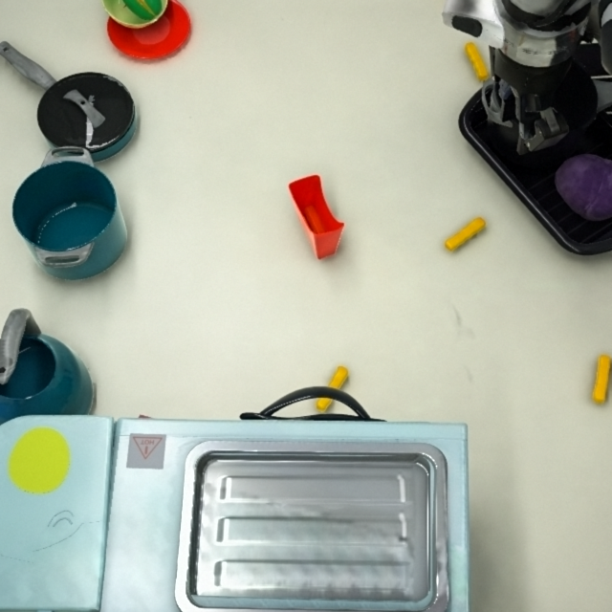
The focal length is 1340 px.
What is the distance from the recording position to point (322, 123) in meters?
1.584

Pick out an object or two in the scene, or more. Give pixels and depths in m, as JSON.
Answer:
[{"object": "red container", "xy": [321, 247], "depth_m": 1.472}, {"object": "yellow fry", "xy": [453, 243], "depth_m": 1.494}, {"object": "metal tray", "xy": [261, 539], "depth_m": 1.158}, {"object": "teal pot", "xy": [70, 190], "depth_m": 1.525}]

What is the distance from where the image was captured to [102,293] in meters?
1.496

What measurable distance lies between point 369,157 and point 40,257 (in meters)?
0.400

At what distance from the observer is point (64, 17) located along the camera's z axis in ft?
5.477

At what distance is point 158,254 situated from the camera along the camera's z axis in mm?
1515

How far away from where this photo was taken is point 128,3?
1614 millimetres

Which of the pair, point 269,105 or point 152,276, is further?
point 269,105

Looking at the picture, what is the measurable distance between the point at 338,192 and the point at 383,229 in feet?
0.233

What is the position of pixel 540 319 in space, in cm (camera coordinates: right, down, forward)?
(25.6, 1.5, 146.2)

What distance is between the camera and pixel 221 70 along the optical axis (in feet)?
5.329

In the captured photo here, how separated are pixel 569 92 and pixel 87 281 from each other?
0.591m

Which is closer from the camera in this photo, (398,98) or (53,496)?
(53,496)

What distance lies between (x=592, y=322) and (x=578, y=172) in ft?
0.541

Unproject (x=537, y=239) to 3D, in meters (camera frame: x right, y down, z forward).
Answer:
(0.260, -0.075, 1.506)

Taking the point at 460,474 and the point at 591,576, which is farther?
the point at 591,576

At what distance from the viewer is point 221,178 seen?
5.106 ft

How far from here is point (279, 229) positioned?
152.3 cm
